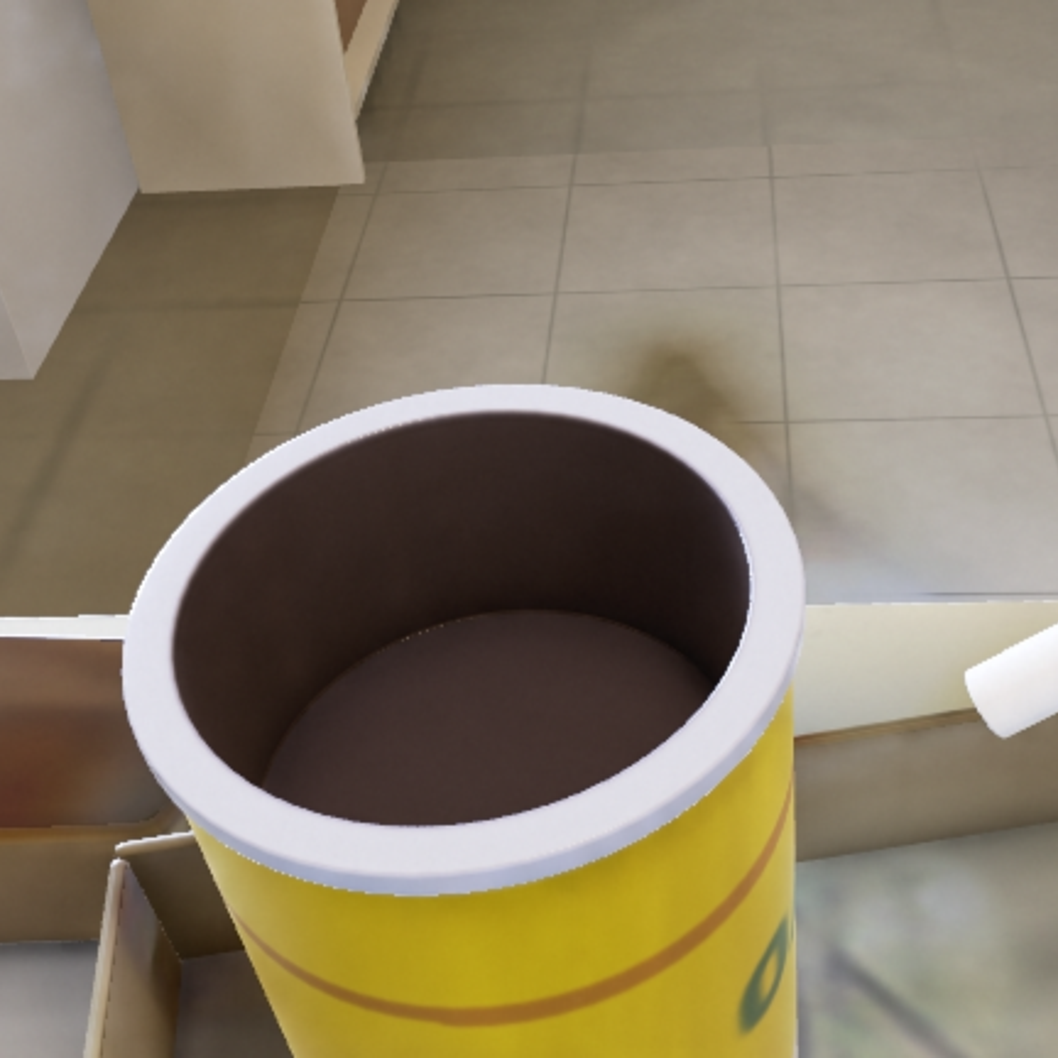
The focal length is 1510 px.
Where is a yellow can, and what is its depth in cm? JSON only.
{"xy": [530, 860], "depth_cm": 23.9}
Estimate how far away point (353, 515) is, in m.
0.337
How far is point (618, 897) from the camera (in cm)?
25.7
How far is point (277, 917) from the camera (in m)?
0.270
